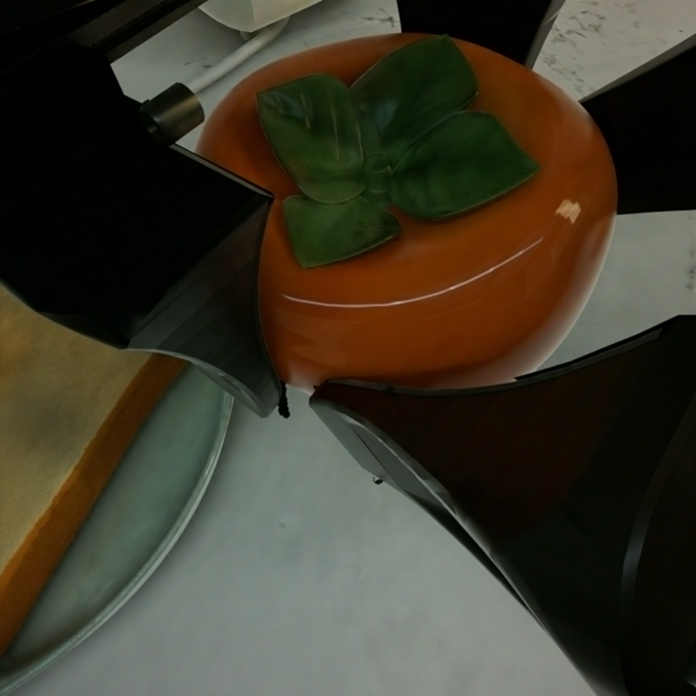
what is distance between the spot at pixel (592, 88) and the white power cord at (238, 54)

18.0 centimetres

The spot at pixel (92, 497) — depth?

16.3 centimetres

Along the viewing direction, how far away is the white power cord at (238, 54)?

29.4 centimetres

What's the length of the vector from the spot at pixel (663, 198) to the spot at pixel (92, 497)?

16.8 centimetres

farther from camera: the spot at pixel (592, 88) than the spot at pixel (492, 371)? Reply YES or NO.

YES

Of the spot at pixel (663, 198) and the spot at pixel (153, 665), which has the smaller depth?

the spot at pixel (663, 198)

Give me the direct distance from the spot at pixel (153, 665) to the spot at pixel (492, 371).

12.3 centimetres

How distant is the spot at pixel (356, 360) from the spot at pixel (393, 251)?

1.9 centimetres

